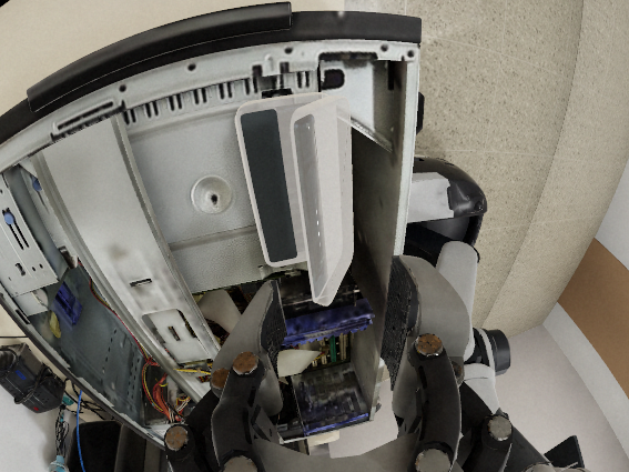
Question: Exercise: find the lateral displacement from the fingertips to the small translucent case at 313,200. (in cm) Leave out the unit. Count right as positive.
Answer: -0.9

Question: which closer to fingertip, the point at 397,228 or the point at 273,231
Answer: point at 273,231

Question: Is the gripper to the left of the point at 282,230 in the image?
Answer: No.

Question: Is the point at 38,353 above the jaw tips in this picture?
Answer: No.

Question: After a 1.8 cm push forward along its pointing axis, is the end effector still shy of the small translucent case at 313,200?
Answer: Yes.

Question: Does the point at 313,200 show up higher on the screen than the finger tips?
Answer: Yes.

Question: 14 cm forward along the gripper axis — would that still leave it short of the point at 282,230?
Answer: No.

